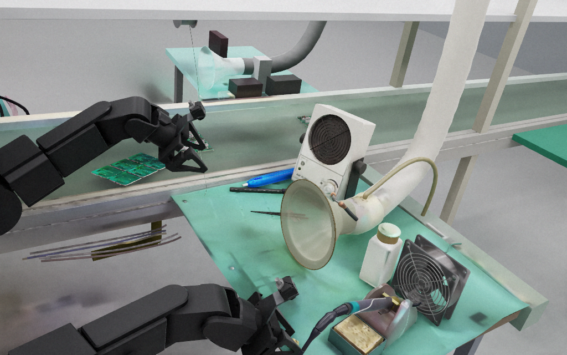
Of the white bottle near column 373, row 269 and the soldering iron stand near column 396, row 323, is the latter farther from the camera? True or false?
False.

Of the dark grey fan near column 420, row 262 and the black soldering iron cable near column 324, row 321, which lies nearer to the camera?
The black soldering iron cable.

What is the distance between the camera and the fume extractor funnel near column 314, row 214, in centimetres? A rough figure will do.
~104 centimetres.

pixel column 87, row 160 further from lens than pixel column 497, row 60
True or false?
False.

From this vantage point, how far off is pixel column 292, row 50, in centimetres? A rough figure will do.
~191 centimetres.

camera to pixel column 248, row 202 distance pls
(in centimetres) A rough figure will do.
~119 centimetres.

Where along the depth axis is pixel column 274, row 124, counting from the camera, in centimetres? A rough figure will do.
~162 centimetres.

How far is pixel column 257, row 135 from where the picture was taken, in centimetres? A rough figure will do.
~153 centimetres.

